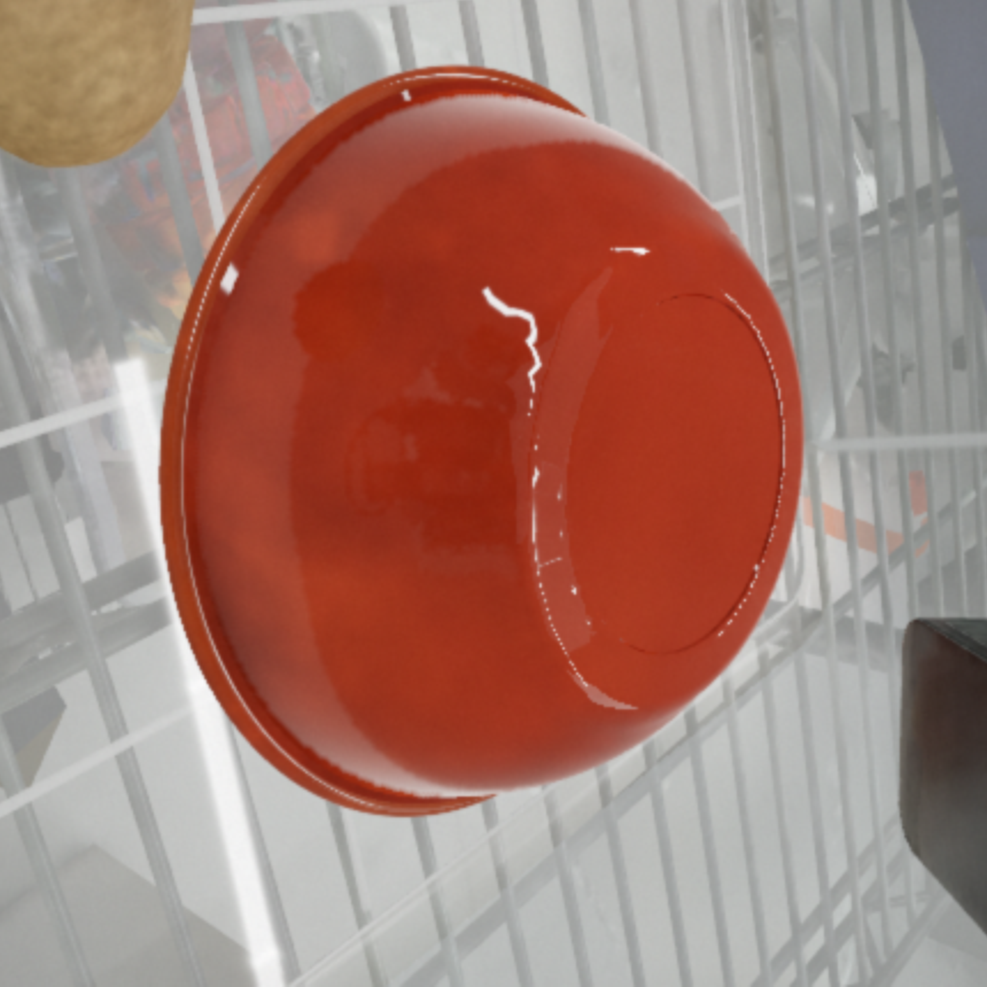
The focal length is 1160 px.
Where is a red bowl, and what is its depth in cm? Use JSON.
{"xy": [588, 501], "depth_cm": 19.6}
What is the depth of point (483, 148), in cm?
20.6
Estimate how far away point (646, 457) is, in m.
0.21
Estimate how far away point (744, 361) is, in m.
0.23
